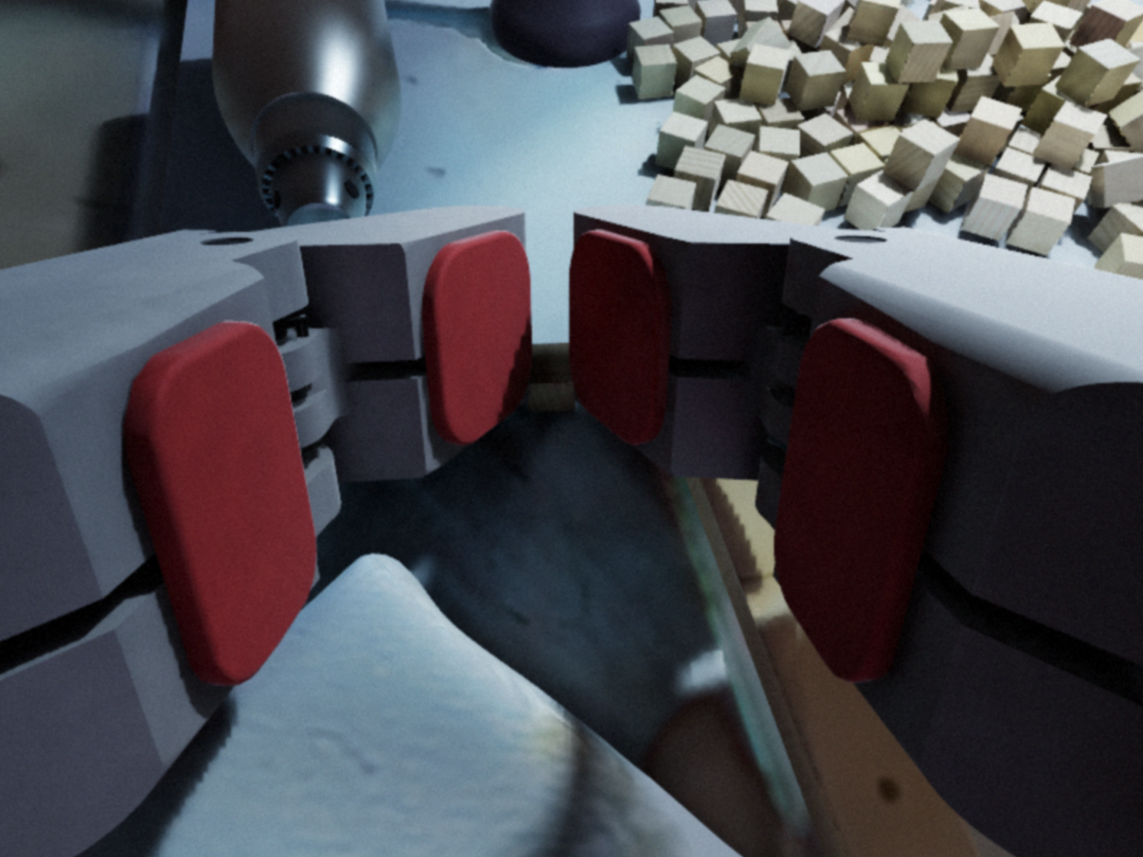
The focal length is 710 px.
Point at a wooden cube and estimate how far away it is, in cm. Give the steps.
Position in the image: (1080, 77)
Endpoints: (1072, 56), (1119, 89)
Span in pixels = sqrt((1119 - 1072)**2 + (89 - 56)**2) = 57 px
True span ~ 1.4 cm
Depth = focal length * true span / span in pixels = 710 * 1.4 / 57 = 17.4 cm
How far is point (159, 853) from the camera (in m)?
0.084
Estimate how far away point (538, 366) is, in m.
0.141
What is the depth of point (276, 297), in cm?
8.1
